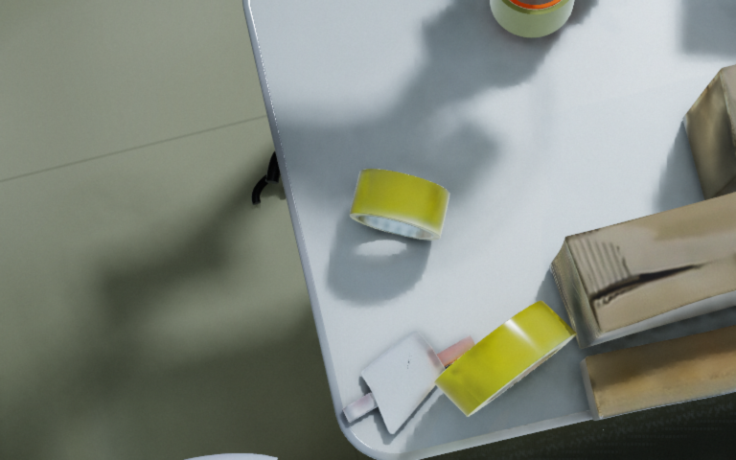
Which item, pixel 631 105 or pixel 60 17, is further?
pixel 60 17

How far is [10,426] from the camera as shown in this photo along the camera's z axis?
72.74 inches

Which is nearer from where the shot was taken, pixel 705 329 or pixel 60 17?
pixel 705 329

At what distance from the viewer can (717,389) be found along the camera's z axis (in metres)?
0.982

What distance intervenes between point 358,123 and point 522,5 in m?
0.215

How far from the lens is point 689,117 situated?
1093 millimetres

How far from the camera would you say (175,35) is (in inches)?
78.03

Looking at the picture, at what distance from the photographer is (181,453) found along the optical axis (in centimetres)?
181.0

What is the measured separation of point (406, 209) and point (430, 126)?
0.484 feet

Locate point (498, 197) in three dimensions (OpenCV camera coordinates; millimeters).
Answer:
(139, -34, 1115)

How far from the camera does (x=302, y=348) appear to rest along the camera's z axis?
1.831 metres

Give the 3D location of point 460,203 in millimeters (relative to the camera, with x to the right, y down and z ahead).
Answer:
(98, -28, 1117)

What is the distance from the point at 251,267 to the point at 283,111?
0.748 m

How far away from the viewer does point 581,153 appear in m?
1.117

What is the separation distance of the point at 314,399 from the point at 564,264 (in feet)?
2.898

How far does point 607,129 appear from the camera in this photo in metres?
1.120
